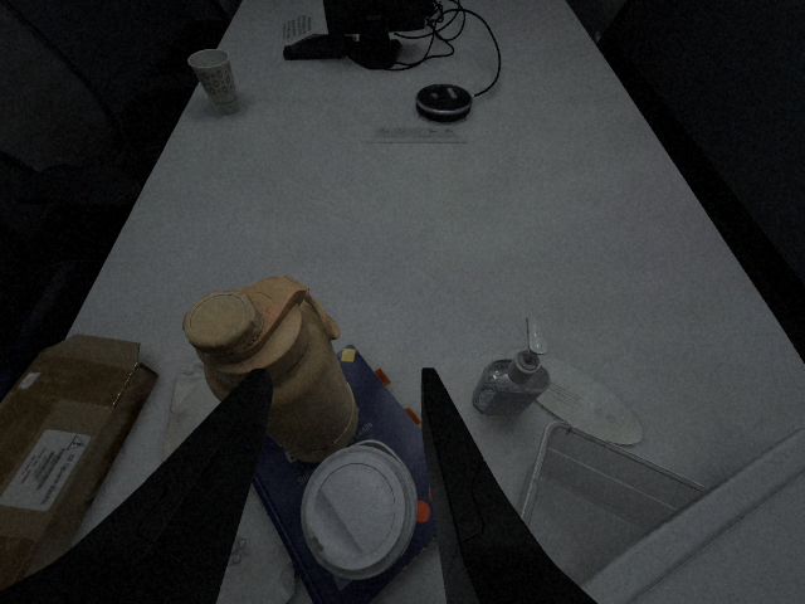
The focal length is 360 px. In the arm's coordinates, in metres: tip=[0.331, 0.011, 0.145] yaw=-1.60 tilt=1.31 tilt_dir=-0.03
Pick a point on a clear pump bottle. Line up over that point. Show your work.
Clear pump bottle: at (501, 388)
Spot straight below the gripper: (377, 470)
Gap right in the image ≈ 0.129 m
Gap up in the image ≈ 0.094 m
Image right, in the arm's axes = (cos(yaw), sin(yaw)) = (cos(-1.60), sin(-1.60)) = (-0.029, -1.000)
Image up, in the arm's axes = (-sin(yaw), cos(yaw)) = (1.000, -0.029)
Move = gap right · image right + gap up · image up = 0.129 · (-0.029, -1.000) + 0.094 · (1.000, -0.029) = (0.090, -0.132) m
New position = tip + move = (0.331, 0.011) + (0.090, -0.132) = (0.421, -0.121) m
Length of the move = √(0.090² + (-0.132)²) = 0.160 m
Already lined up (within 0.02 m)? 0.160 ≥ 0.02, so no
